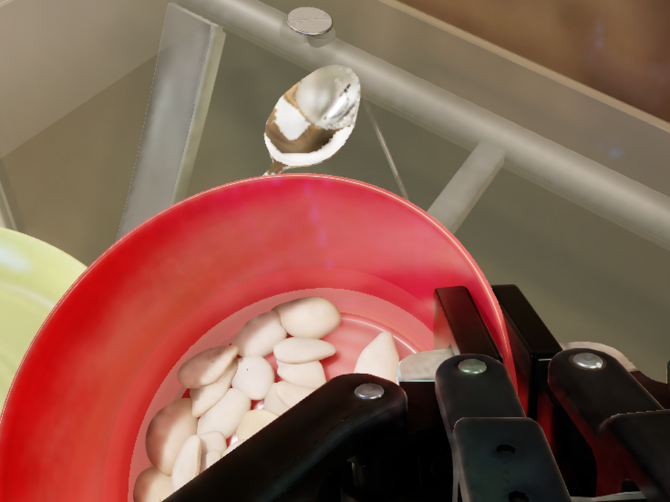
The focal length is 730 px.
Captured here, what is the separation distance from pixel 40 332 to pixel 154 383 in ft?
0.130

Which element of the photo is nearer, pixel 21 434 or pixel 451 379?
pixel 451 379

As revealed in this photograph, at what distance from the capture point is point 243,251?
20.4 centimetres

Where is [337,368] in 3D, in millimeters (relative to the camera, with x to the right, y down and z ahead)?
(1, 33, 204)

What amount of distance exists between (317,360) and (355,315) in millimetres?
17

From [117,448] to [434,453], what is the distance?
113mm

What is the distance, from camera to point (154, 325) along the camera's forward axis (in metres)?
0.206

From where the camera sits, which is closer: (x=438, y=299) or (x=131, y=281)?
(x=438, y=299)

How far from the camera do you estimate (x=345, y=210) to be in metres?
0.185

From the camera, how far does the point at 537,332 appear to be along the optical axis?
0.458 ft

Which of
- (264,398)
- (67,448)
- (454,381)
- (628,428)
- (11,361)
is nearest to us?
(628,428)

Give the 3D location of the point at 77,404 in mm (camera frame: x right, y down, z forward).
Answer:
(-67, 40, 190)

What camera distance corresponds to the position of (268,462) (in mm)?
100

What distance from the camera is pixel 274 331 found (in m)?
0.212

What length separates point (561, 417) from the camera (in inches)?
4.83

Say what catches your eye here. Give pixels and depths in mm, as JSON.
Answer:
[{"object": "silver spoon", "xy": [315, 108], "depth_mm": 387}, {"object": "pumpkin seed", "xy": [211, 438], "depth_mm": 200}]

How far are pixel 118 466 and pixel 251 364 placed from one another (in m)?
0.045

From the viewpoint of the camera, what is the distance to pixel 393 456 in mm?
114
